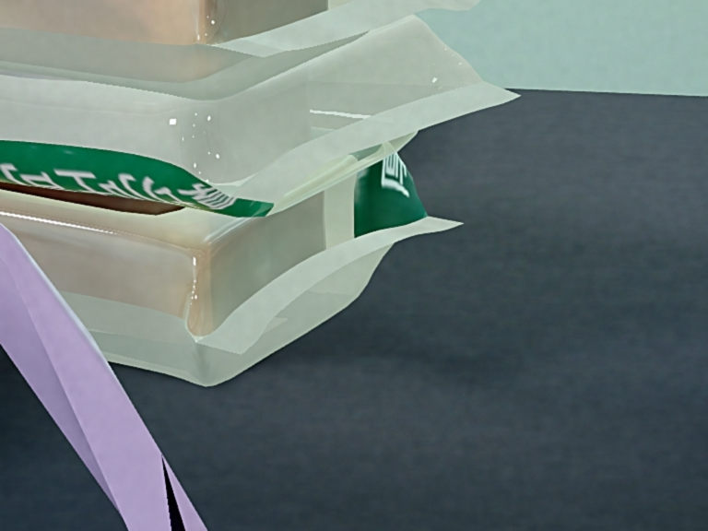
The depth of the surface at <41, 336> is 0.194 metres.
distance from the surface at <41, 336> to the surface at <98, 154> is roughly 0.369 metres
The surface at <11, 156> has a depth from the camera of 0.576 metres.
The depth of the surface at <162, 187> is 0.558 metres.
The distance from the camera to the surface at <355, 204> is 0.619 metres.
